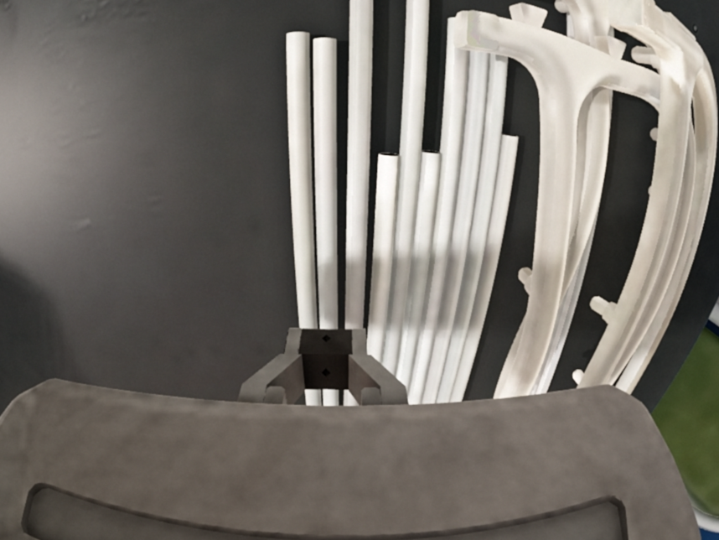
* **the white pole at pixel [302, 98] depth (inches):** 5.8
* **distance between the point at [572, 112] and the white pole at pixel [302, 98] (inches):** 4.3
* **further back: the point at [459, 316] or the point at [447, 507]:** point at [459, 316]
